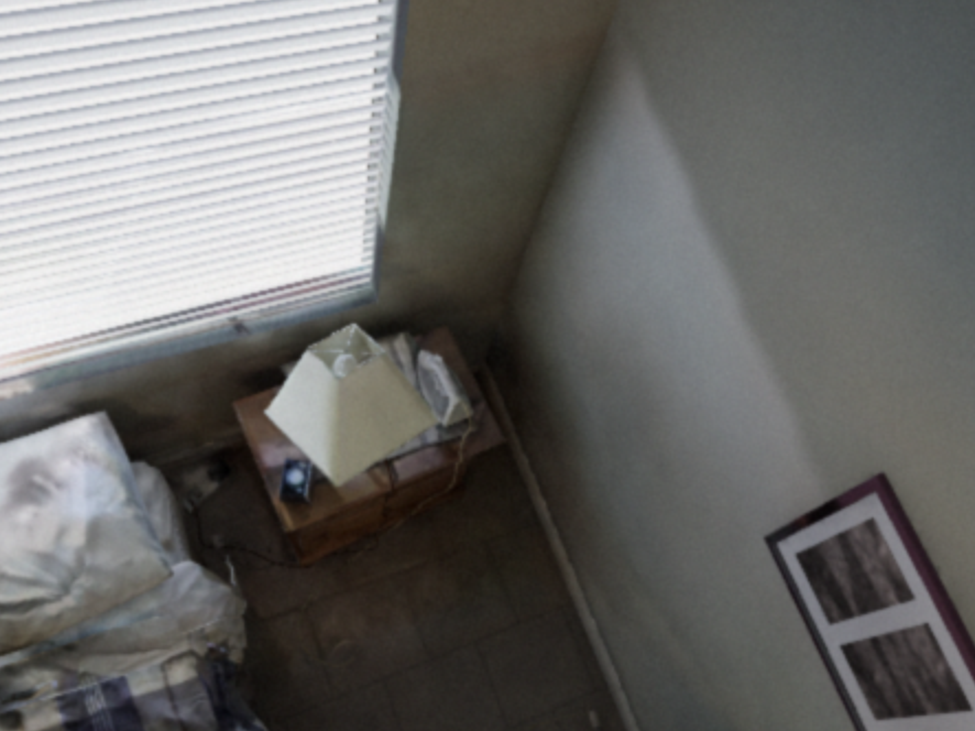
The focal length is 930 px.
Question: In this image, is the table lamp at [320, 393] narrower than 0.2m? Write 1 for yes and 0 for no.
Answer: 0

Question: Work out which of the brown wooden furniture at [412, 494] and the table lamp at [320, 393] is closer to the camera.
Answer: table lamp

